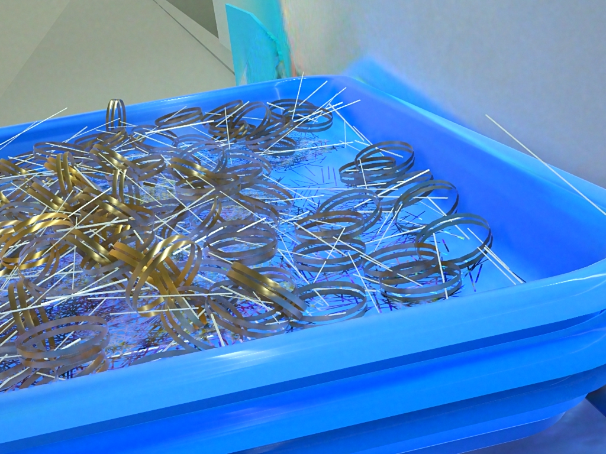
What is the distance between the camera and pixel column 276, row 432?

Roughly 21.4 centimetres from the viewpoint.

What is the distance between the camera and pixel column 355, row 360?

Roughly 20.9 centimetres from the viewpoint.

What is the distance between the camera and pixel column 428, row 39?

Roughly 44.0 centimetres from the viewpoint.

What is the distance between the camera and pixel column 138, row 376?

Roughly 20.4 centimetres from the viewpoint.

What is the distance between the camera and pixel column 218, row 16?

Roughly 131.8 centimetres from the viewpoint.

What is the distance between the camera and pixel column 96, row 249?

Roughly 30.5 centimetres from the viewpoint.

